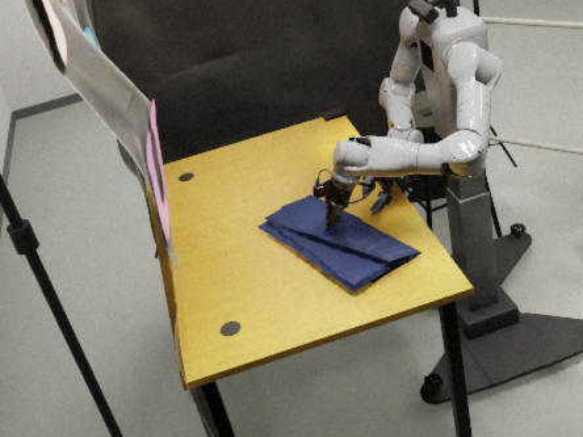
> How far away from the viewer does the blue jeans located at (356, 251) sit, in metres?
2.32 meters
> Is the spot at (454, 72) or the spot at (208, 30) the nearer one?
the spot at (454, 72)
> For my depth test, please say which of the spot at (254, 97) and the spot at (490, 280) is the farther object.
the spot at (254, 97)
